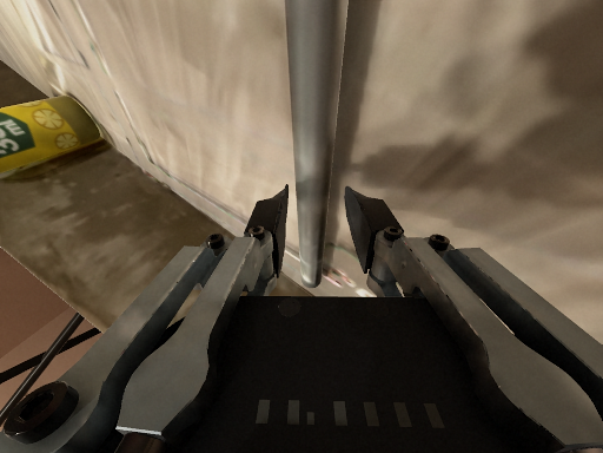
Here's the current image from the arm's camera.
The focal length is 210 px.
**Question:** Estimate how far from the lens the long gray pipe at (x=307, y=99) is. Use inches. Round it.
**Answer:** 3 inches or so.

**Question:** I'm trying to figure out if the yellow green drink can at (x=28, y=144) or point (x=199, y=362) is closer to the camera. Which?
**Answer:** Point (x=199, y=362) is closest.

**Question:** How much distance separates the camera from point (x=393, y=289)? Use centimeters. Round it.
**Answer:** I'd say 7 centimeters.

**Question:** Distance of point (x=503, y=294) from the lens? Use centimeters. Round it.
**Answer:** Its depth is about 4 centimeters.

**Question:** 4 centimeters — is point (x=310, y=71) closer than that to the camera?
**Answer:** Nope

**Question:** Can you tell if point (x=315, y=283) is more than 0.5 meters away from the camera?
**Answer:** Nope

